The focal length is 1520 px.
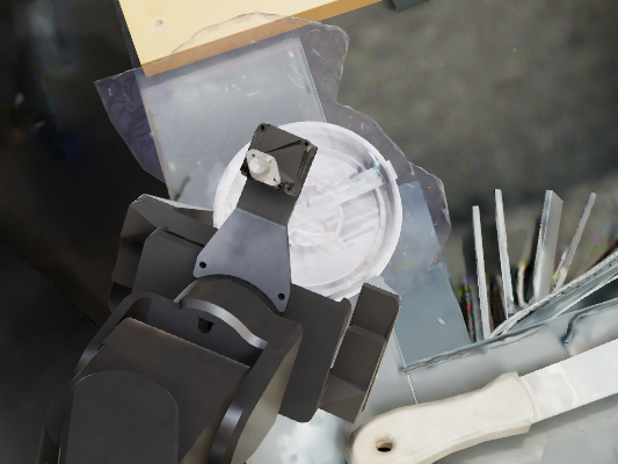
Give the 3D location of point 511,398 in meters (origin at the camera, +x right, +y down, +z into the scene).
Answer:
(0.109, 0.089, 0.811)

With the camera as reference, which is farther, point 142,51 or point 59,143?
point 59,143

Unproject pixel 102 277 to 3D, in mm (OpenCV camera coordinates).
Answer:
(-249, 55, 1833)

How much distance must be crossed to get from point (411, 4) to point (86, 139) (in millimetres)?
772

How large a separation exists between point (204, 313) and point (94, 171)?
1.238 meters

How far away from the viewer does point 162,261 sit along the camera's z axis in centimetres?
71.7

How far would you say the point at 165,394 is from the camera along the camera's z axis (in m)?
0.588

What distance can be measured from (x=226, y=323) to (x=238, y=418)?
0.052m

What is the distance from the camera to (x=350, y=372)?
73.3 cm

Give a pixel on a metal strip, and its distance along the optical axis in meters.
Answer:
(551,198), 1.127 meters

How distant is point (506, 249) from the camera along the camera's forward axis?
3.631ft

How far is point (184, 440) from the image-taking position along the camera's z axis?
58.6 cm

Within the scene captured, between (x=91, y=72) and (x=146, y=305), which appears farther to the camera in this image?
(x=91, y=72)

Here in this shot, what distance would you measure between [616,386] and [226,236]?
24.9cm

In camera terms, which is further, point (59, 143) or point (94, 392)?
point (59, 143)

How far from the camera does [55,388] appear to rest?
1.549 m

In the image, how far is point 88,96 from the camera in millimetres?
1905

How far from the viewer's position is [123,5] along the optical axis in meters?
0.889

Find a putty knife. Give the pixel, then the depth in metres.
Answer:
(448, 417), 0.809 metres
